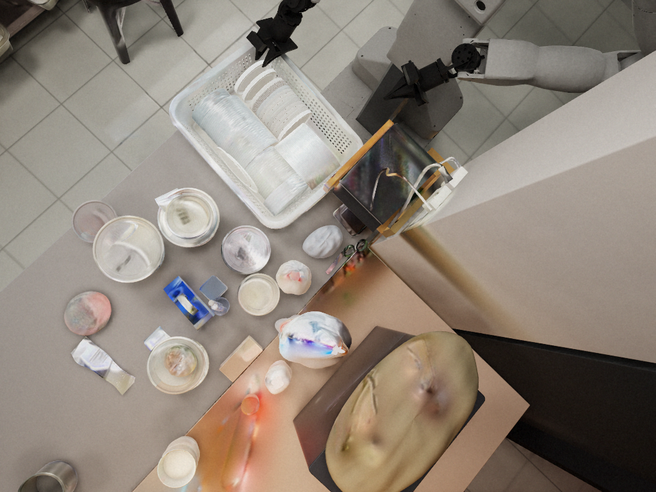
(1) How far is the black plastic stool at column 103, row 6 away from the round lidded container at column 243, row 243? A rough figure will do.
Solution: 1.2 metres
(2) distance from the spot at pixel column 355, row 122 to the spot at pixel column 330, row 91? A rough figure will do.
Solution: 0.2 metres
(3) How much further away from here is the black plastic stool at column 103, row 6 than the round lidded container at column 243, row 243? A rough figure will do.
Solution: 0.5 metres
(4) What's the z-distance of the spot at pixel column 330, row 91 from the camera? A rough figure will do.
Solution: 2.0 metres
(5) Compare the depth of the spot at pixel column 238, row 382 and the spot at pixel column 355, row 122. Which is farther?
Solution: The spot at pixel column 355, row 122
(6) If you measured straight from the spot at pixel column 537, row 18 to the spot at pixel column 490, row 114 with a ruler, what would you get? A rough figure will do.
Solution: 0.6 metres
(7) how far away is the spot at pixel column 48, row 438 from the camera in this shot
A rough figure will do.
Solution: 1.2 metres
